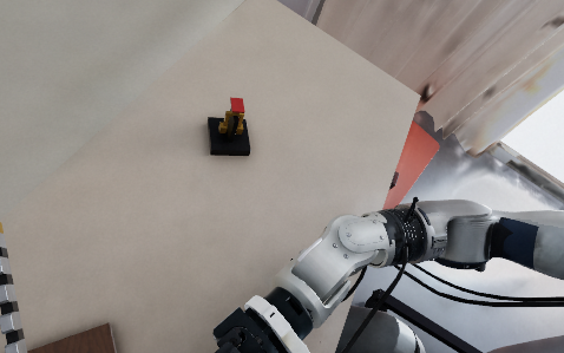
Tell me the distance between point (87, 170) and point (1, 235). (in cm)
It's about 18.5 cm.
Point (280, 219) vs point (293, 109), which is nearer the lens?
Point (280, 219) is in front.
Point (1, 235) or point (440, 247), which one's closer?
Point (1, 235), it seems.
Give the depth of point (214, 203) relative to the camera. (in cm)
I'd estimate 40.6 cm.
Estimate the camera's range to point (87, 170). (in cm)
About 37.6 cm.
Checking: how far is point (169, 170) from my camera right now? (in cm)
About 40.9 cm.
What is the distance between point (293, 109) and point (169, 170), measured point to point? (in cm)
Roughly 23.5 cm in a straight line.
